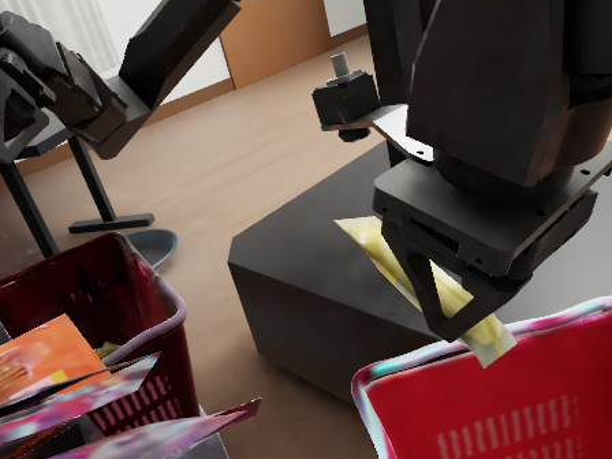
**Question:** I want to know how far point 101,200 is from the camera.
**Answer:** Roughly 174.6 cm.

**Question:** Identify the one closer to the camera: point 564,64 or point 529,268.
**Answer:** Point 564,64.

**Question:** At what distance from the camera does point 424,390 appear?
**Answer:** Roughly 46.1 cm.

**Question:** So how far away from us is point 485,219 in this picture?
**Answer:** Roughly 21.2 cm.

